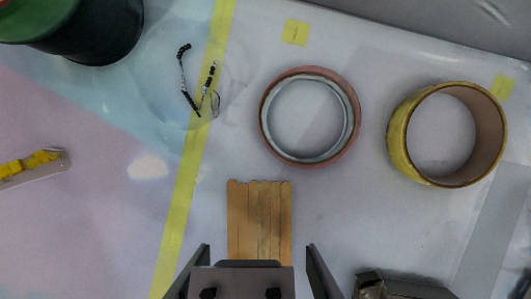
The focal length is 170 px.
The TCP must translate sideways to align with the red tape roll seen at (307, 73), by 3.9 cm to the right.
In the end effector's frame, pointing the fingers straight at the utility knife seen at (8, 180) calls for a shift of 21.1 cm to the left and 5.7 cm up.
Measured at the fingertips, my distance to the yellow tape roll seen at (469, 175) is 18.5 cm.
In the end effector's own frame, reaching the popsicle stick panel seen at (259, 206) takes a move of 0.1 cm to the right, 3.2 cm up and 2.2 cm forward.
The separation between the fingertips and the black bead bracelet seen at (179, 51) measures 17.9 cm.
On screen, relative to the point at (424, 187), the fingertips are lower.
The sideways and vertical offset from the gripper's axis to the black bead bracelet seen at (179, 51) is 6.6 cm to the left and 16.5 cm up.
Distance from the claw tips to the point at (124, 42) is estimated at 20.2 cm.
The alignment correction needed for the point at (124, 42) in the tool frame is 10.8 cm to the left and 17.0 cm up.
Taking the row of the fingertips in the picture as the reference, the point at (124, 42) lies above it.
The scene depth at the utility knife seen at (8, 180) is 14.8 cm.
